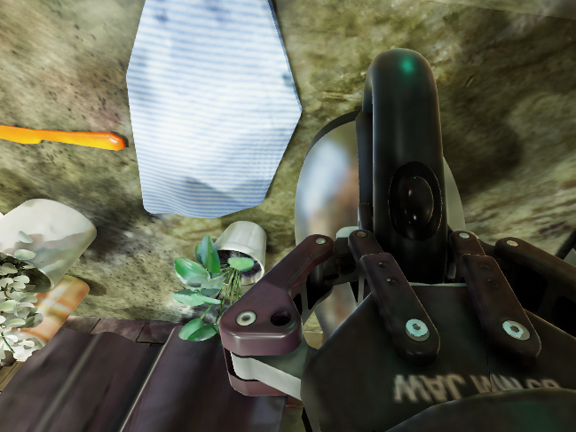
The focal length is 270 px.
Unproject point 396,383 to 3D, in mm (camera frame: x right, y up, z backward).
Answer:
(27, -39, -61)

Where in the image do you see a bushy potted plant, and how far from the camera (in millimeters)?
(28, 237), 387 millimeters

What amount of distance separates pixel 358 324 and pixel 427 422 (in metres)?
0.042

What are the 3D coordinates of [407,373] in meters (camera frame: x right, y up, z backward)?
(0.030, -0.038, -0.062)

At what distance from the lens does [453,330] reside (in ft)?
0.230

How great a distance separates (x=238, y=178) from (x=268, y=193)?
48 millimetres

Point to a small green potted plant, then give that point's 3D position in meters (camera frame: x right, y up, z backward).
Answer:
(231, 268), at (-0.062, -0.066, -0.377)

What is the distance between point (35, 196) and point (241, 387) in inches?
19.14

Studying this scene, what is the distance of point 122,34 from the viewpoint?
269 mm

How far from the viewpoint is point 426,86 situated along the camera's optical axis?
116mm

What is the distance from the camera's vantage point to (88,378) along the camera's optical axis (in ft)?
1.826

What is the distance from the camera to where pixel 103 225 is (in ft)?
1.557

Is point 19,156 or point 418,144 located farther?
point 19,156

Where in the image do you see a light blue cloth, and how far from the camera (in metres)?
[184, 65], 0.258 metres

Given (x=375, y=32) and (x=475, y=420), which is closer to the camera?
(x=475, y=420)

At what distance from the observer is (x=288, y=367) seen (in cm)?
7.7

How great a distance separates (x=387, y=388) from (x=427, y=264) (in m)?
0.063

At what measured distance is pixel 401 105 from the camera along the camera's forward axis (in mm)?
116

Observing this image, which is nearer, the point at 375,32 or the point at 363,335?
the point at 363,335

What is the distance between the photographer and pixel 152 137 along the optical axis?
0.320 meters
